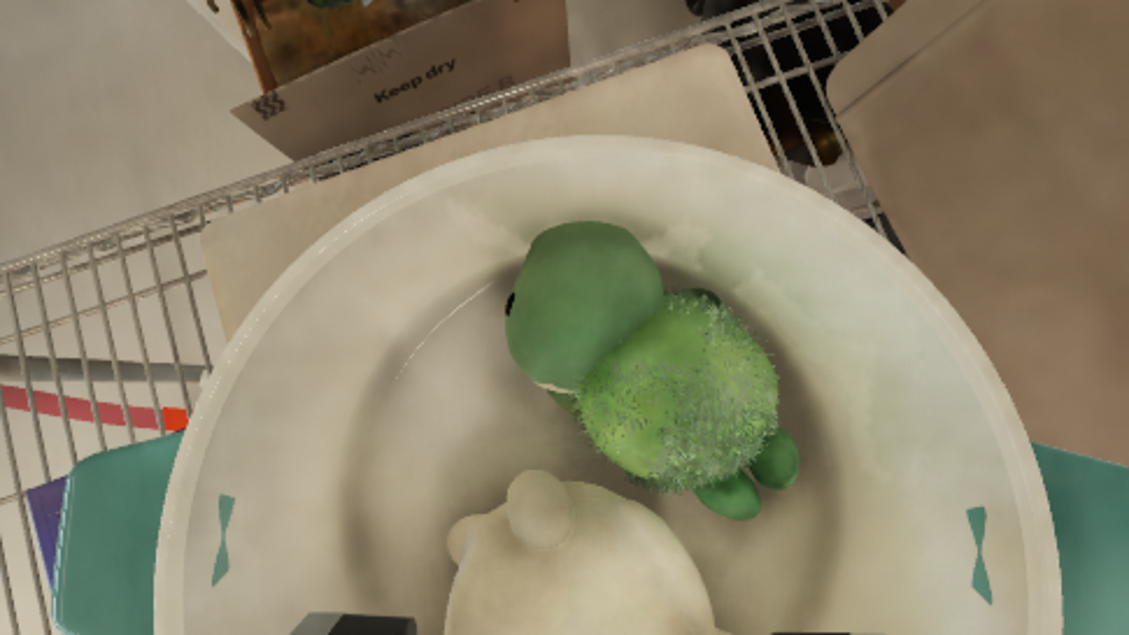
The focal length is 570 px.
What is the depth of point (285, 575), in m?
0.109
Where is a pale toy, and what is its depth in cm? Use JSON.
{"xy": [545, 582], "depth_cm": 10.9}
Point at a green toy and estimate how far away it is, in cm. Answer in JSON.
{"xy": [699, 370], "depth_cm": 11.0}
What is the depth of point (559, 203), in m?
0.108
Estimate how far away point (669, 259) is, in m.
0.137
